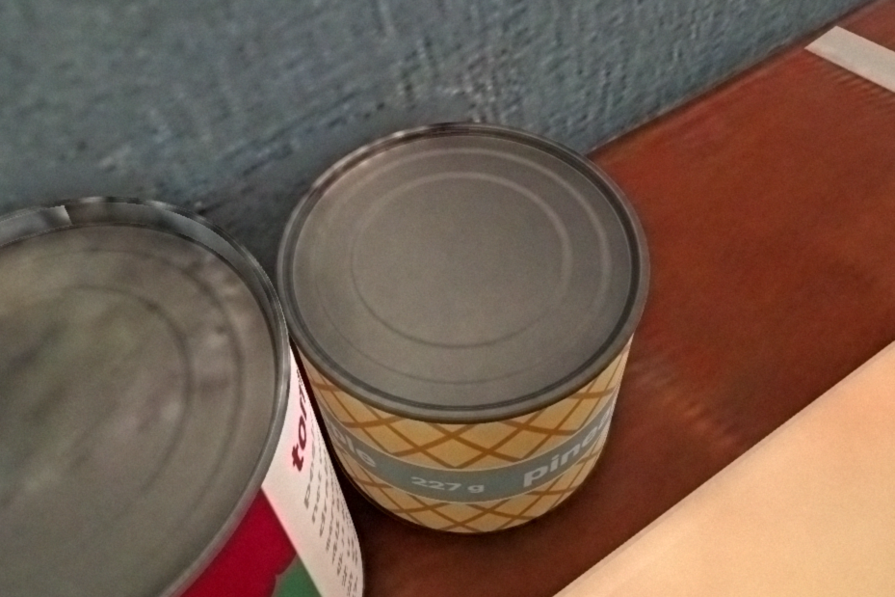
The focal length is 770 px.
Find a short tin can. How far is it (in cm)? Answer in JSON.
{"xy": [422, 269], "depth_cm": 13.5}
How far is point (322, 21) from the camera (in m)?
0.143
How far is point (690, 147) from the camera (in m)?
0.218
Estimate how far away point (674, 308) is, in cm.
18.4
